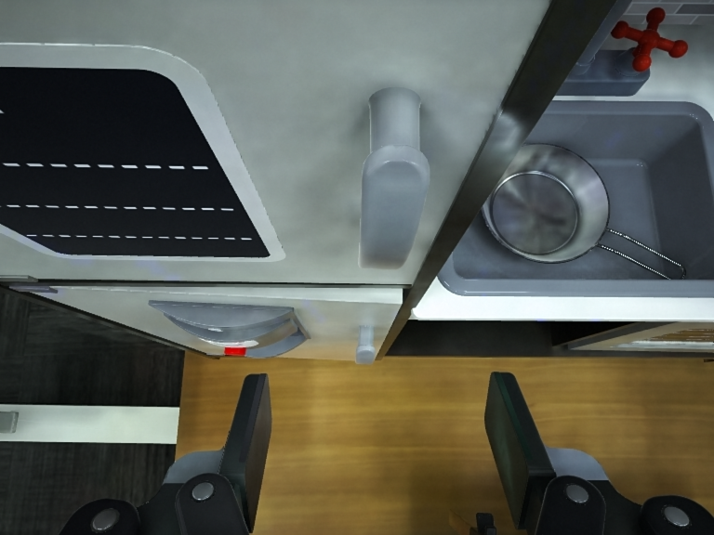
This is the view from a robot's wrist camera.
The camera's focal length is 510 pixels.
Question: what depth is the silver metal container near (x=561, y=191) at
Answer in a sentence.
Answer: Its depth is about 20.4 in.

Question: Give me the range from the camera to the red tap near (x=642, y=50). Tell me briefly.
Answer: Estimated at 16.3 in.

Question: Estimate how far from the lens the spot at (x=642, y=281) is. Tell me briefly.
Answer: Roughly 16.5 in from the viewpoint.

